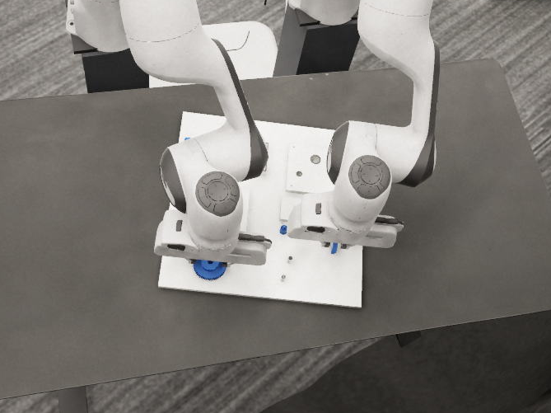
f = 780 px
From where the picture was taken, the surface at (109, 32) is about 1.63 meters away.
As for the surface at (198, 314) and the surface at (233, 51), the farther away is the surface at (233, 51).
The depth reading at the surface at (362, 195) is 1.24 meters.
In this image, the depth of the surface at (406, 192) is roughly 1.61 meters.
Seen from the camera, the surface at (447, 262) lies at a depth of 1.56 meters.
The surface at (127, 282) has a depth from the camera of 1.46 meters.
